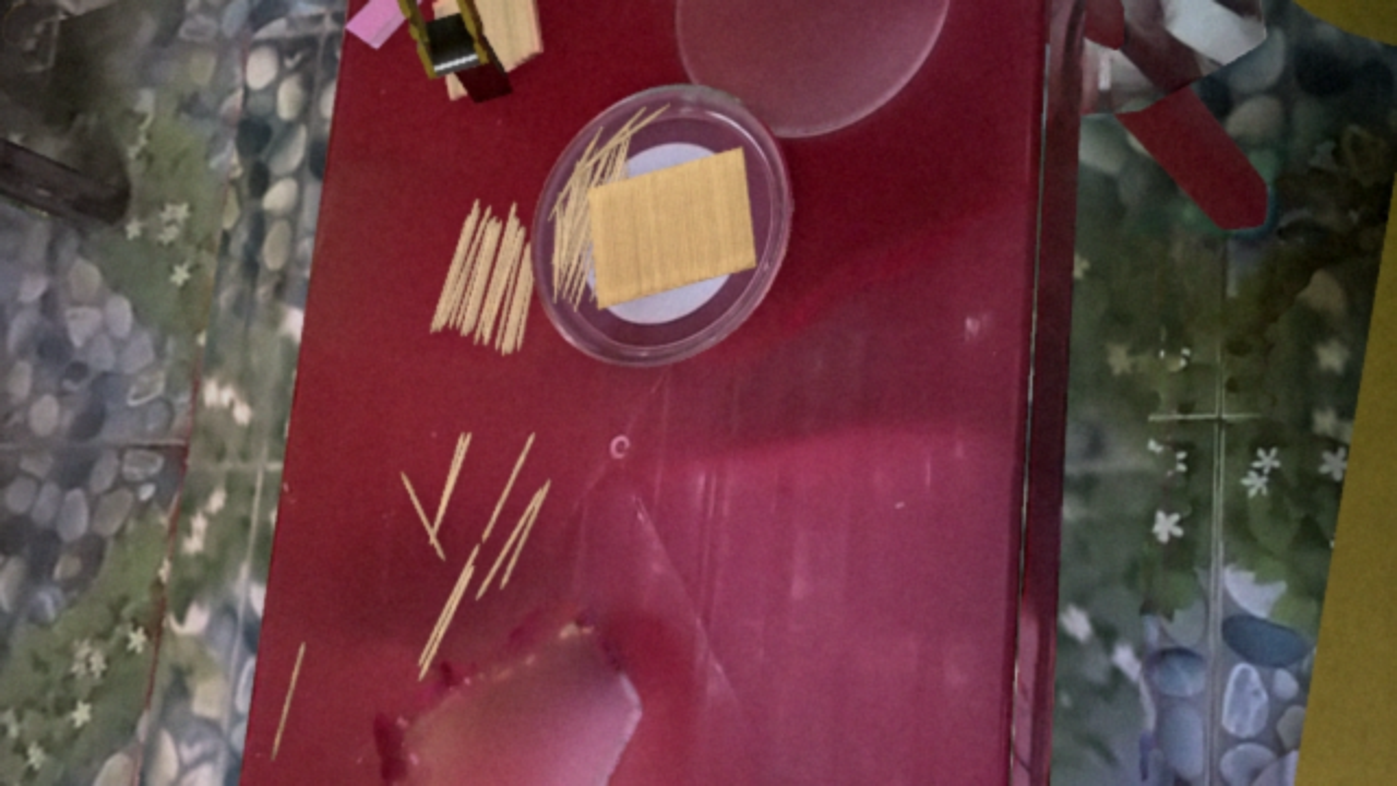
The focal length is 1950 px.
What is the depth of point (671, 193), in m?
0.983
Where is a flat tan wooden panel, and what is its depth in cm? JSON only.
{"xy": [693, 239], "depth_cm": 97.1}
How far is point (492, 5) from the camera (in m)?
1.066
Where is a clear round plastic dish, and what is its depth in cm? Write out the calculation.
Pixel: (688, 322)
Opposite edges: (595, 358), (727, 93)
Size in the image = √((727 - 595)² + (358 - 93)²) = 296 px
True size ≈ 14.8 cm
Distance = focal length · true size / size in the image = 1950 · 14.8 / 296 = 97.5 cm
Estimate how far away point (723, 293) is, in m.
0.960
